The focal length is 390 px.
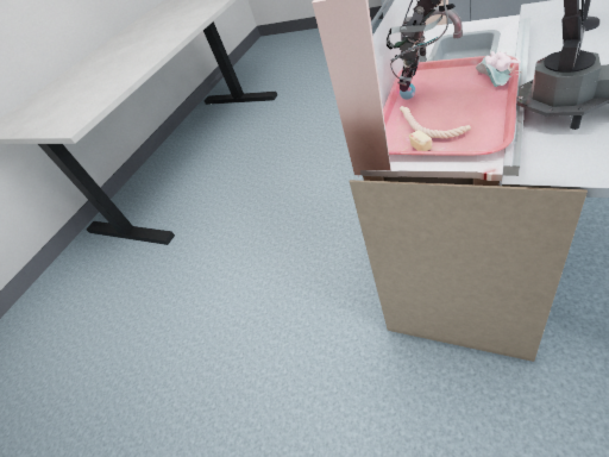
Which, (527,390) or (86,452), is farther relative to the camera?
(86,452)

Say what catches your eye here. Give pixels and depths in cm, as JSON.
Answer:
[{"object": "cream twisted rope", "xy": [432, 132], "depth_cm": 87.7}, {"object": "teal cloth", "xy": [501, 77], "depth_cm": 96.5}, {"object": "brown panel", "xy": [420, 252], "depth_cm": 101.9}, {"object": "pink bunny", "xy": [495, 60], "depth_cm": 98.4}]

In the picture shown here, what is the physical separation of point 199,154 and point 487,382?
2.169 m

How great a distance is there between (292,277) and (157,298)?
665 mm

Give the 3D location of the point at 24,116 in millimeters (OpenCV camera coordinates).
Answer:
(-1336, -536, 1865)

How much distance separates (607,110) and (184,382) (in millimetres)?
1544

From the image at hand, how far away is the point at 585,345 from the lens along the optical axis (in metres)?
1.204

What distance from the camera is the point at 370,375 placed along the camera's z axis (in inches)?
52.16

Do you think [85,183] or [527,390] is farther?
[85,183]

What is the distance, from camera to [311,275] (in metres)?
1.686

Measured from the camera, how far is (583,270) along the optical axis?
4.483 ft

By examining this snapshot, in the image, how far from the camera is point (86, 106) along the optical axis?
1715 mm

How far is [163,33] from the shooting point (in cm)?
217.0

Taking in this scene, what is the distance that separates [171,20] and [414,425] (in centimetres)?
242.0

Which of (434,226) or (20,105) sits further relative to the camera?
(20,105)

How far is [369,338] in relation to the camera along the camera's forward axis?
1416 millimetres

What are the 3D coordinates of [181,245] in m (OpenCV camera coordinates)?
(-0.648, 0.091, 2.059)

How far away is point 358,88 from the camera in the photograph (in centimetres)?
74.8
